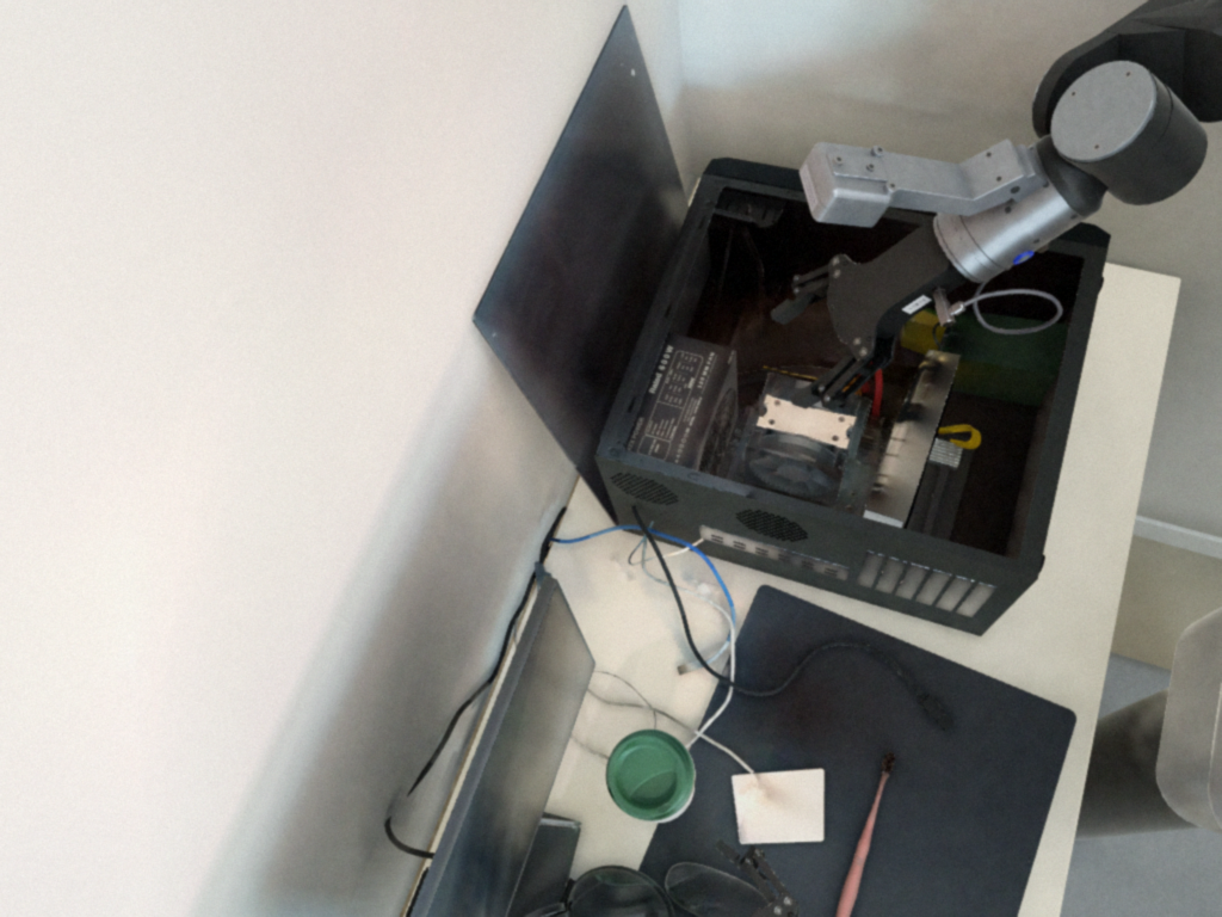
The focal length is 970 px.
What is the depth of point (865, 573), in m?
0.952
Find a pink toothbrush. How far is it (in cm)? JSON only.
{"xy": [847, 897], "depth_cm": 92.5}
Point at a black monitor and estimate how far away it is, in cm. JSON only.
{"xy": [541, 711], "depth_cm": 80.4}
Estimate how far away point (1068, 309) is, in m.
1.023
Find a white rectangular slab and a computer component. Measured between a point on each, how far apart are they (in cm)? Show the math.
White rectangular slab: pixel (801, 814), depth ≈ 96.3 cm
Computer component: pixel (919, 441), depth ≈ 92.9 cm
Gap in the image plane ≈ 38.5 cm
Depth gap = 96.3 - 92.9 = 3.4 cm
Straight-line distance = √(gap in the image plane² + depth gap²) = √(38.5² + 3.4²) = 38.6 cm
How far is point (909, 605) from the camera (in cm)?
100.2
